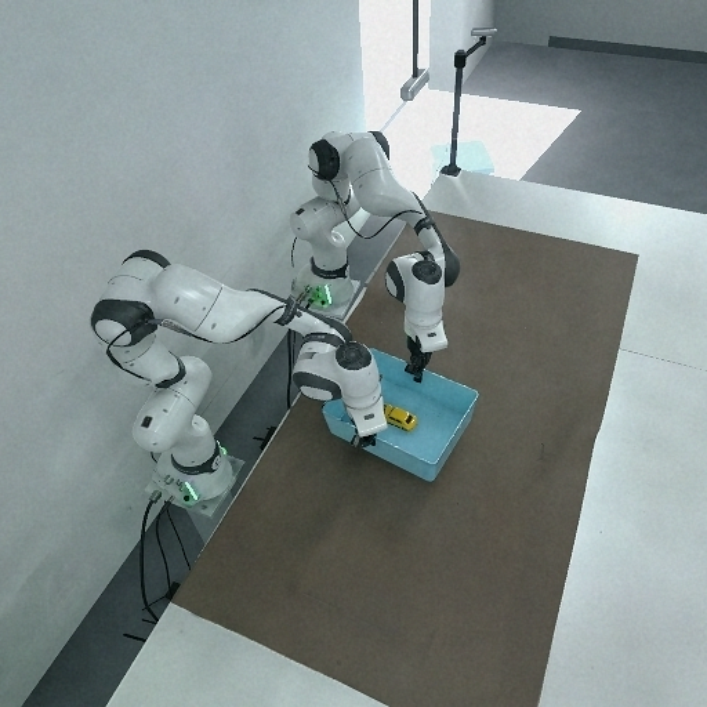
> Tell me the distance from the camera to pixel x=275, y=554. Tell me briefly.
Approximately 1.44 m.
> Which has more distance from the camera: pixel x=281, y=192 or the yellow toy car near x=392, y=412? Tell me briefly.
Pixel x=281, y=192 lies farther out.
> which one is more distant pixel x=195, y=675 or pixel x=109, y=7
Tell me briefly.
It's pixel x=109, y=7.
> Which is nearer in depth, pixel x=68, y=254 or pixel x=641, y=587? Tell me briefly.
Pixel x=641, y=587, it seems.
> How much distance lies between the yellow toy car near x=392, y=412 and pixel x=275, y=554, point to point? Tell me briefly.
About 0.45 m apart.
> Taking depth into account, what's the distance between pixel x=246, y=646 and pixel x=195, y=675? Tell me briefly.
Estimated: 0.11 m.
